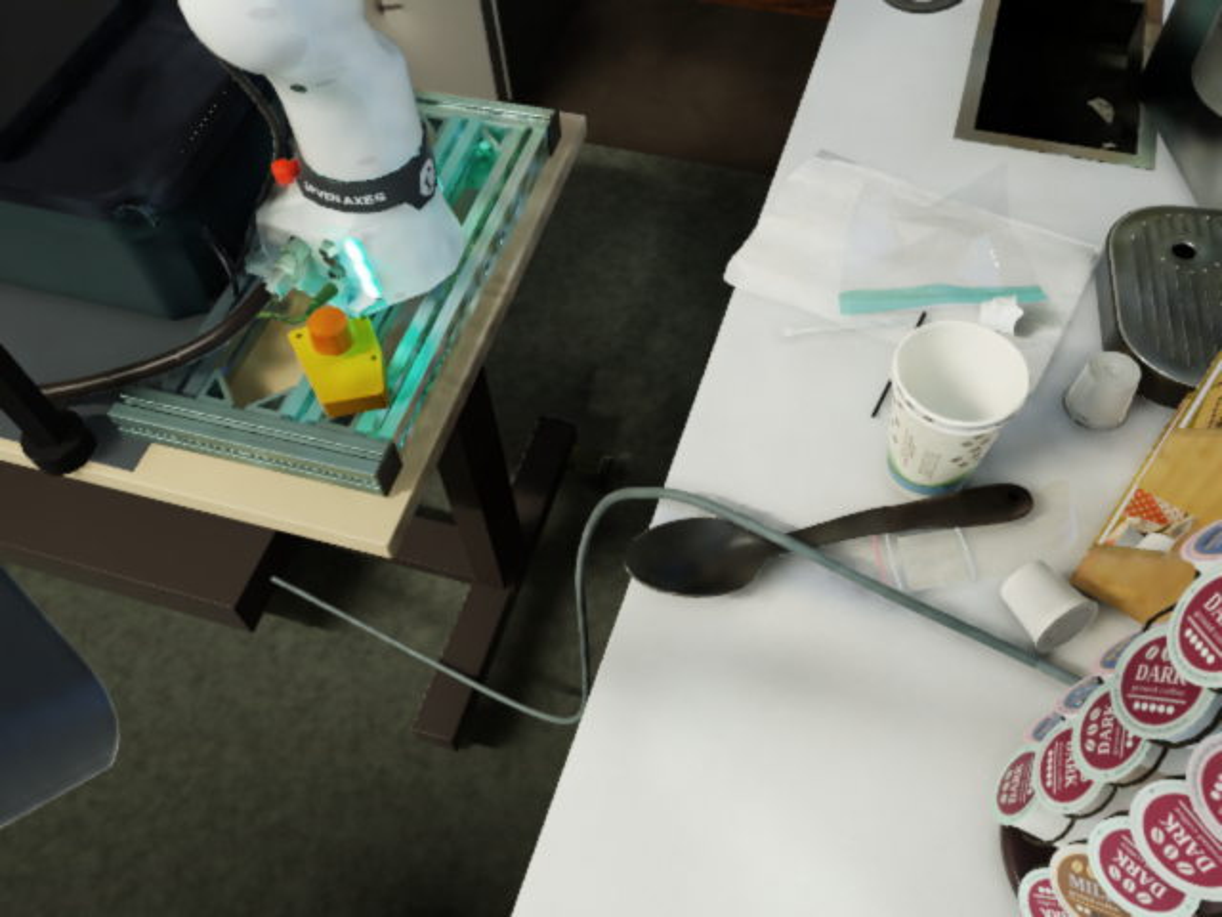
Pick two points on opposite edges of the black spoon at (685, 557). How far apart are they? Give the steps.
Real size ≈ 10.9 cm
Edge pixels: (622, 557), (770, 557)
Size in pixels = 770 - 622 = 148 px
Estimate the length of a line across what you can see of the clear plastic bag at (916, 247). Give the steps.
Real size ≈ 14.3 cm
Edge pixels: (844, 259), (1013, 232)
Size in pixels = √((1013 - 844)² + (259 - 232)²) = 171 px
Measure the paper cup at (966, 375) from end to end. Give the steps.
Real size ≈ 9.0 cm
Edge pixels: (893, 375), (1029, 375)
Size in pixels = 1029 - 893 = 136 px
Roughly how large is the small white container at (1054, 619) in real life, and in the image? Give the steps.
Real size ≈ 6.1 cm
Edge pixels: (1025, 563), (1073, 637)
Size in pixels = √((1073 - 1025)² + (637 - 563)²) = 88 px
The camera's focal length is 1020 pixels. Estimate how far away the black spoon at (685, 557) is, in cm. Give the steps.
Distance from the camera = focal length · real size / size in pixels = 1020 · 10.9 / 148 = 75.1 cm
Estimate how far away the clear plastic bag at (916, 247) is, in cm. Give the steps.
Distance from the camera = focal length · real size / size in pixels = 1020 · 14.3 / 171 = 85.3 cm
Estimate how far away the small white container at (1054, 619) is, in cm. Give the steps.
Distance from the camera = focal length · real size / size in pixels = 1020 · 6.1 / 88 = 70.7 cm
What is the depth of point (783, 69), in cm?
244.5
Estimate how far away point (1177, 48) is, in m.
0.938
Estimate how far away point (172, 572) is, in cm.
151.6
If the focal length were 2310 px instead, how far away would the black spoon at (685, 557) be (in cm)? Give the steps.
Distance from the camera = focal length · real size / size in pixels = 2310 · 10.9 / 148 = 170.1 cm
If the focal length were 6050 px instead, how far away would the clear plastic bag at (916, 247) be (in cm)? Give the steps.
Distance from the camera = focal length · real size / size in pixels = 6050 · 14.3 / 171 = 505.9 cm
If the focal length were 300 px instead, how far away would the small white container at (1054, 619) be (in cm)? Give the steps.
Distance from the camera = focal length · real size / size in pixels = 300 · 6.1 / 88 = 20.8 cm
